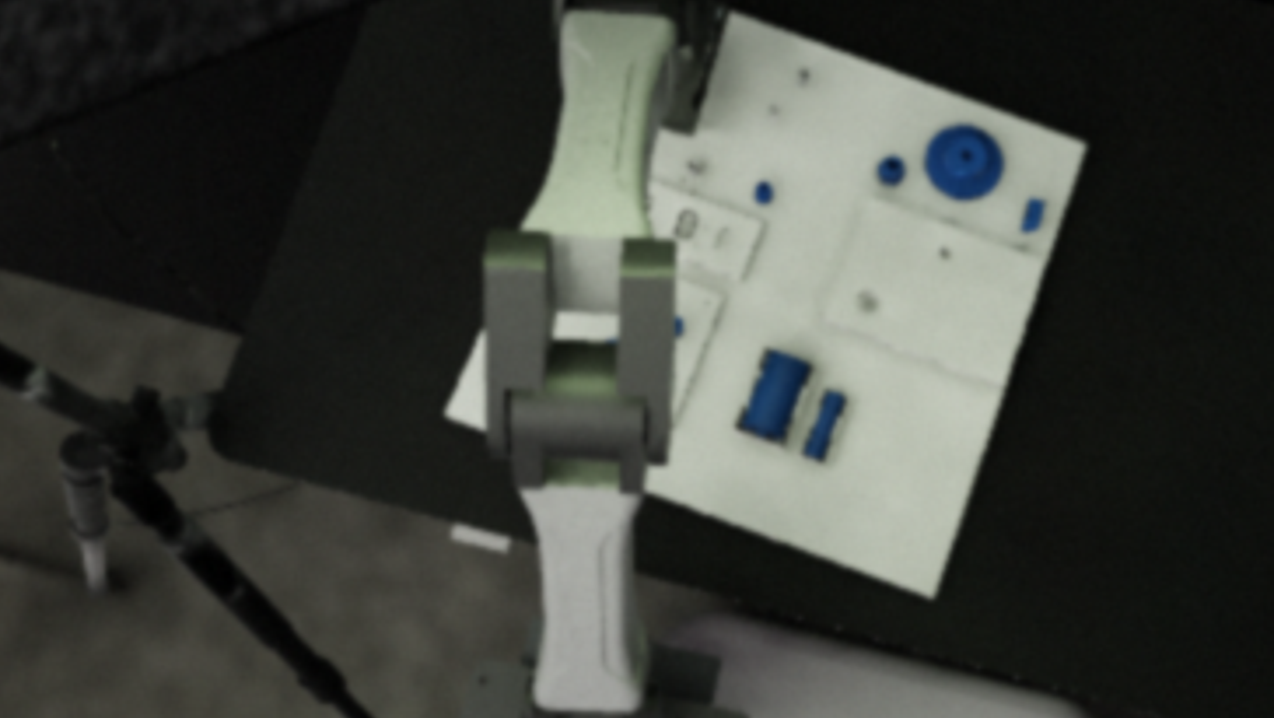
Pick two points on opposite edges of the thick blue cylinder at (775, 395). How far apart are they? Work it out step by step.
Physical size ≈ 6.3 cm
Edge pixels: (760, 437), (790, 356)
Size in the image = √((790 - 760)² + (437 - 356)²) = 86 px
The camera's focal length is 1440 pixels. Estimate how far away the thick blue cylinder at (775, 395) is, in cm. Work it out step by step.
Distance = focal length · physical size / size in the image = 1440 · 6.3 / 86 = 105.5 cm
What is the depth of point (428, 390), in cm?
106.9
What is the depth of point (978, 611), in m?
1.063
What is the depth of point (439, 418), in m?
1.065
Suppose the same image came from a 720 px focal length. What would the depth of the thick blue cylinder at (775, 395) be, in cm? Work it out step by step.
Distance = focal length · physical size / size in the image = 720 · 6.3 / 86 = 52.7 cm
